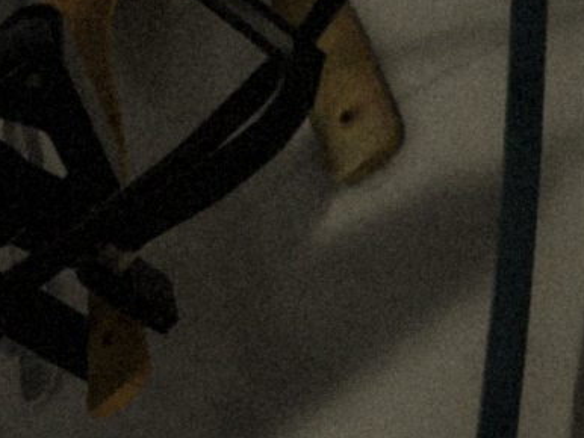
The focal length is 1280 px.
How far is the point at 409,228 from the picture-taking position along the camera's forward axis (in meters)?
0.369

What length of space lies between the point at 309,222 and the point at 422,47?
0.215 ft

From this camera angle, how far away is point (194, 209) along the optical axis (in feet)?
0.474

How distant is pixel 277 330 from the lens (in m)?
0.389

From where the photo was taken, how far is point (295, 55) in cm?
15.5

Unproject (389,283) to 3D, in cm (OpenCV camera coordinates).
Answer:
(2.8, 1.8, 36.5)

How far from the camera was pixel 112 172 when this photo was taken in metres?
0.336

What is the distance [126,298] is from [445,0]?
139 millimetres

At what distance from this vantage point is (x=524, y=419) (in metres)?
0.312

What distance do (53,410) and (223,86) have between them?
0.438 ft

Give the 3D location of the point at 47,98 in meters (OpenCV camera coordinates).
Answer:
(-0.061, -0.030, 0.315)

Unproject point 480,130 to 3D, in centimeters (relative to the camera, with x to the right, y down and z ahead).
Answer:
(5.4, -2.5, 36.7)

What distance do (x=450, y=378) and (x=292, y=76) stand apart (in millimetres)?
194

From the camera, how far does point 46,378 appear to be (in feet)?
1.516

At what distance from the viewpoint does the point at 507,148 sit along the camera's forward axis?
0.960 ft

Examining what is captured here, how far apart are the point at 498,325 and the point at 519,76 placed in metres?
0.059

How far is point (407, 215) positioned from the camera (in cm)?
37.2
